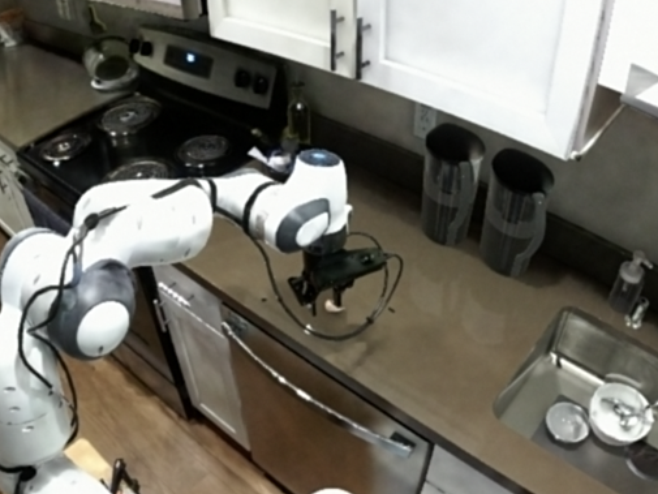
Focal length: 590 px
Q1. Find the distance between pixel (133, 261) and pixel (16, 488).
[A] 8 cm [B] 18 cm [C] 37 cm [D] 78 cm
A1. C

Q2. Depth to pixel (640, 382), please.
[A] 86 cm [B] 127 cm
A2. B

Q3. Of the two, pixel (133, 261) and pixel (147, 385), which is closest to the camera?
[A] pixel (147, 385) [B] pixel (133, 261)
A3. B

Q4. I want to know how far pixel (640, 382) is from pixel (269, 370).
[A] 89 cm [B] 43 cm
A4. A

Q5. How far off is pixel (147, 385) from pixel (128, 89)?
[A] 67 cm [B] 38 cm [C] 117 cm [D] 205 cm
A5. C

